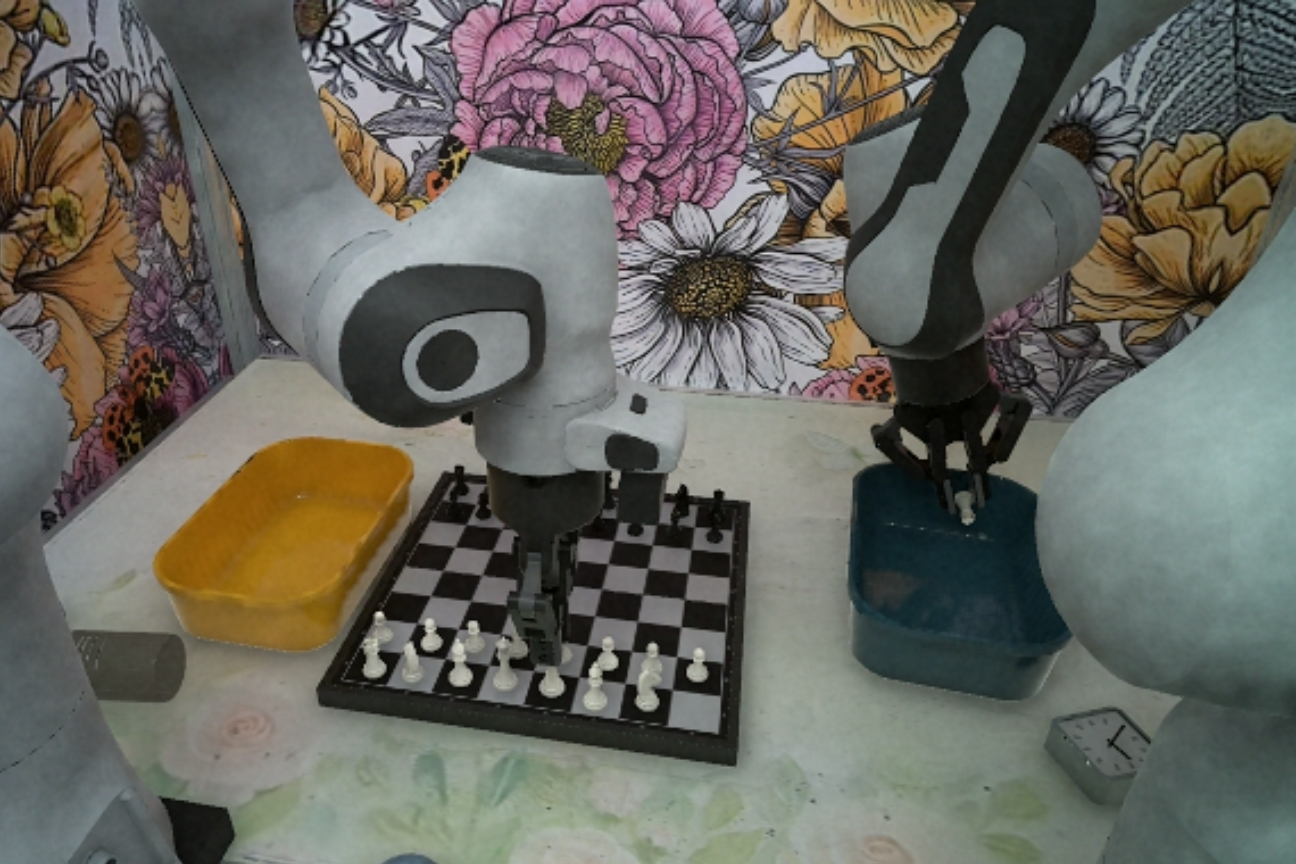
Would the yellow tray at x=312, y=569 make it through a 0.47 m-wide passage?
yes

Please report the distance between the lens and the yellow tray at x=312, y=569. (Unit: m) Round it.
0.84 m

